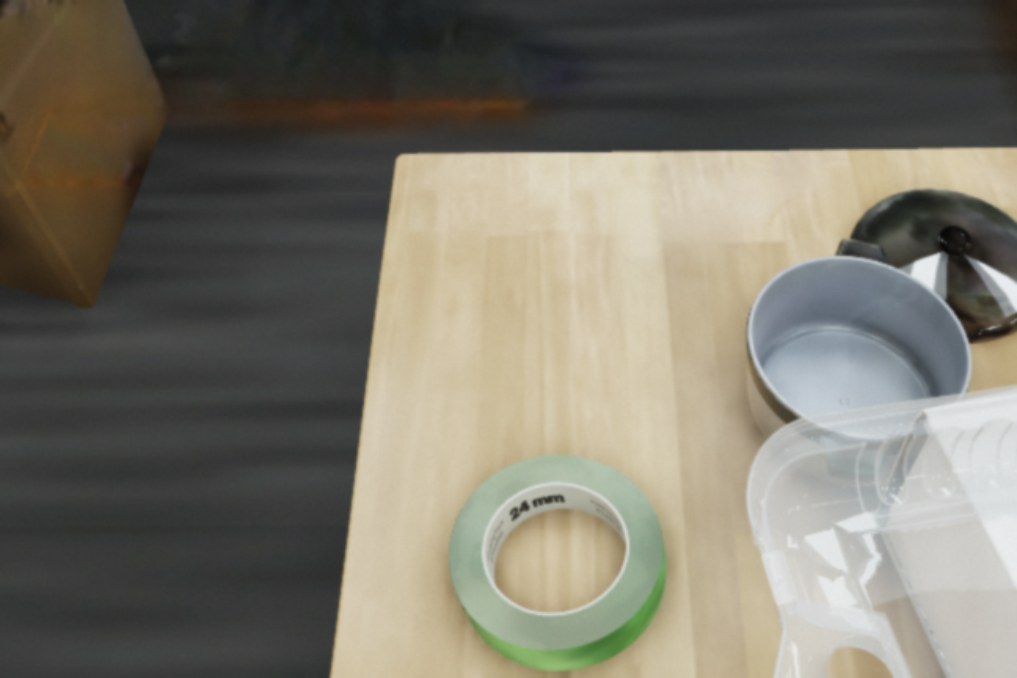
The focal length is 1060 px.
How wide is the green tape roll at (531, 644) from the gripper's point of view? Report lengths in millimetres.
111
